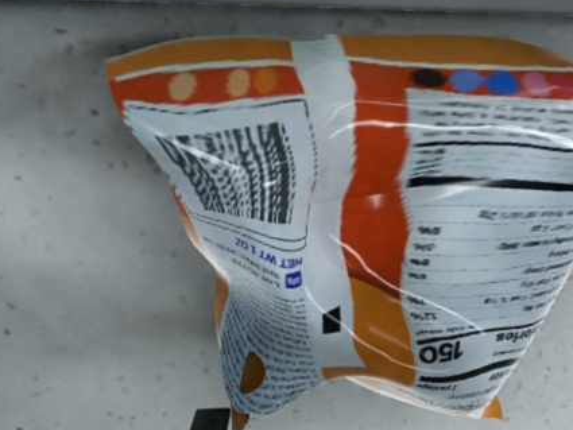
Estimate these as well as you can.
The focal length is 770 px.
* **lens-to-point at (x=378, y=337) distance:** 18.5 cm
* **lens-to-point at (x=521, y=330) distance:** 19.7 cm
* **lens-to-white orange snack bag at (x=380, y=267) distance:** 18.8 cm
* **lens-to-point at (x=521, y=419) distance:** 27.6 cm
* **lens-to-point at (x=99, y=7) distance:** 20.1 cm
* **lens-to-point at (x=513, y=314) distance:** 19.4 cm
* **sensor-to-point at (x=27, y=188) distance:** 22.8 cm
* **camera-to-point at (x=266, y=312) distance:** 19.5 cm
